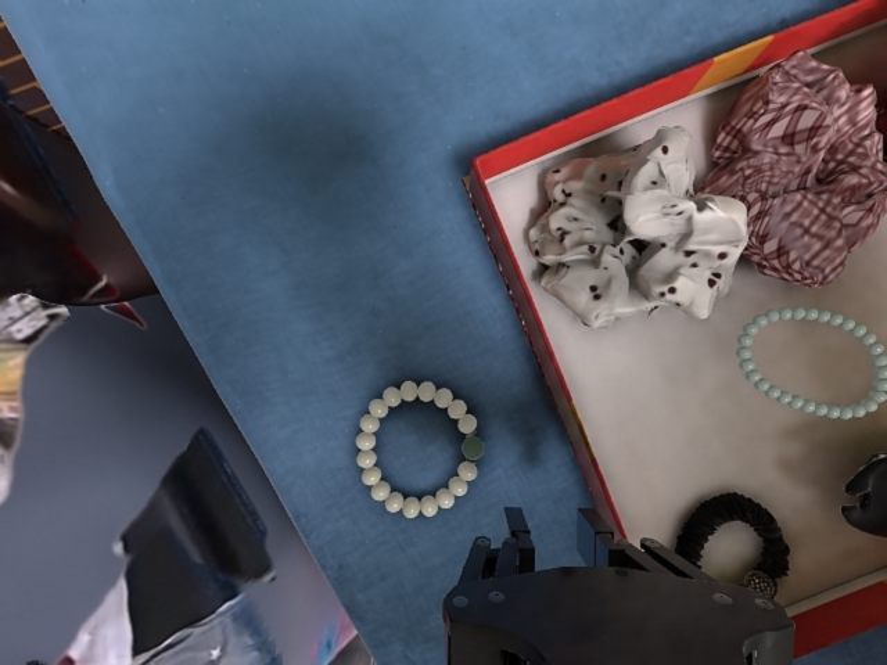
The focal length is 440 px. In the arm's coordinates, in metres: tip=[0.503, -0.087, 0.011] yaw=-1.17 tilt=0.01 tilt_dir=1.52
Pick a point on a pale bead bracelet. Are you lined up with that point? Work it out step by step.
Pale bead bracelet: pixel (835, 410)
Spot straight below the gripper: (528, 486)
Offset right in the image ~ 0.149 m
Offset up in the image ~ 0.043 m
Image right, in the arm's axes = (cos(yaw), sin(yaw)) = (cos(-1.17), sin(-1.17)) = (0.390, -0.921)
Image up, in the arm's axes = (-sin(yaw), cos(yaw)) = (0.921, 0.390)
Move = offset right * image right + offset up * image up = 0.149 * (0.390, -0.921) + 0.043 * (0.921, 0.390) = (0.098, -0.120) m
Target = tip + move = (0.503, -0.087) + (0.098, -0.120) = (0.601, -0.207) m
Distance to move = sqrt(0.098**2 + (-0.120)**2) = 0.155 m
Lined up (within 0.02 m)? 0.155 >= 0.02, so no
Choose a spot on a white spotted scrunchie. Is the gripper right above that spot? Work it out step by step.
White spotted scrunchie: pixel (604, 250)
Spot straight below the gripper: (528, 486)
Offset right in the image ~ 0.025 m
Offset up in the image ~ 0.118 m
Image right, in the arm's axes = (cos(yaw), sin(yaw)) = (cos(-1.17), sin(-1.17)) = (0.390, -0.921)
Image up, in the arm's axes = (-sin(yaw), cos(yaw)) = (0.921, 0.390)
Move = offset right * image right + offset up * image up = 0.025 * (0.390, -0.921) + 0.118 * (0.921, 0.390) = (0.118, 0.023) m
Target = tip + move = (0.503, -0.087) + (0.118, 0.023) = (0.621, -0.064) m
Distance to move = sqrt(0.118**2 + 0.023**2) = 0.120 m
Lined up (within 0.02 m)? 0.120 >= 0.02, so no
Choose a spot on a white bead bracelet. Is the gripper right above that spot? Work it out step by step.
White bead bracelet: pixel (370, 475)
Spot straight below the gripper: (528, 486)
Offset right in the image ~ -0.081 m
Offset up in the image ~ 0.009 m
Image right, in the arm's axes = (cos(yaw), sin(yaw)) = (cos(-1.17), sin(-1.17)) = (0.390, -0.921)
Image up, in the arm's axes = (-sin(yaw), cos(yaw)) = (0.921, 0.390)
Move = offset right * image right + offset up * image up = -0.081 * (0.390, -0.921) + 0.009 * (0.921, 0.390) = (-0.023, 0.078) m
Target = tip + move = (0.503, -0.087) + (-0.023, 0.078) = (0.480, -0.009) m
Distance to move = sqrt((-0.023)**2 + 0.078**2) = 0.081 m
Lined up (within 0.02 m)? 0.081 >= 0.02, so no
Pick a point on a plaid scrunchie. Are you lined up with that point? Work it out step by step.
Plaid scrunchie: pixel (815, 200)
Spot straight below the gripper: (528, 486)
Offset right in the image ~ 0.117 m
Offset up in the image ~ 0.140 m
Image right, in the arm's axes = (cos(yaw), sin(yaw)) = (cos(-1.17), sin(-1.17)) = (0.390, -0.921)
Image up, in the arm's axes = (-sin(yaw), cos(yaw)) = (0.921, 0.390)
Move = offset right * image right + offset up * image up = 0.117 * (0.390, -0.921) + 0.140 * (0.921, 0.390) = (0.175, -0.053) m
Target = tip + move = (0.503, -0.087) + (0.175, -0.053) = (0.678, -0.140) m
Distance to move = sqrt(0.175**2 + (-0.053)**2) = 0.183 m
Lined up (within 0.02 m)? 0.183 >= 0.02, so no
